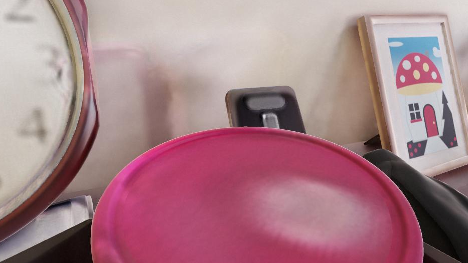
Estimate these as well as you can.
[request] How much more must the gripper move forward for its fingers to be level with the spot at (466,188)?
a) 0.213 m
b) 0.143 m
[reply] a
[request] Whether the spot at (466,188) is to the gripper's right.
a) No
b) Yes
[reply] b
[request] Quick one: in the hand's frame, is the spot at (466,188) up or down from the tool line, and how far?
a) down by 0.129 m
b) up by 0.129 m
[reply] a
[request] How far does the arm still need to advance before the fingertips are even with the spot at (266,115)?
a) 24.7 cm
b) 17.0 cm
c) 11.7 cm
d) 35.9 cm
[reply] b
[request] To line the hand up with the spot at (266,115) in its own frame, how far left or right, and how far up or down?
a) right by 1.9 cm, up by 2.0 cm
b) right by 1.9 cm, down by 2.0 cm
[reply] b
